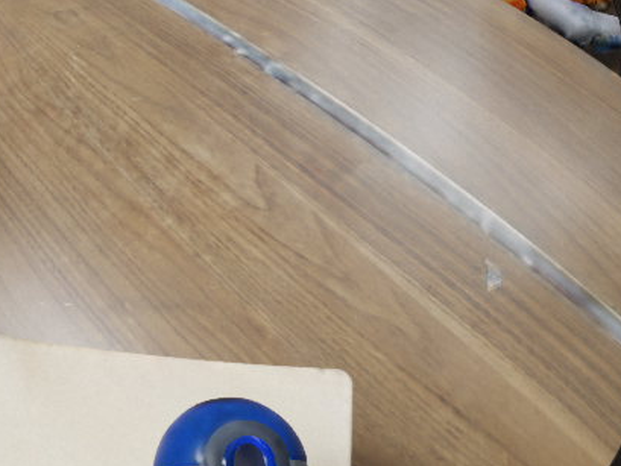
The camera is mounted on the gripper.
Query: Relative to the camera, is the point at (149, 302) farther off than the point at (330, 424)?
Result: yes
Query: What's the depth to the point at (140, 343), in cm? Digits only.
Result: 30.3
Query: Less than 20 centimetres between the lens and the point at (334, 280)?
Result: no
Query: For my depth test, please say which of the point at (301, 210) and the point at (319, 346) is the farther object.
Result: point at (301, 210)
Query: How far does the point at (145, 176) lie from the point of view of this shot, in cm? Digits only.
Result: 36.6
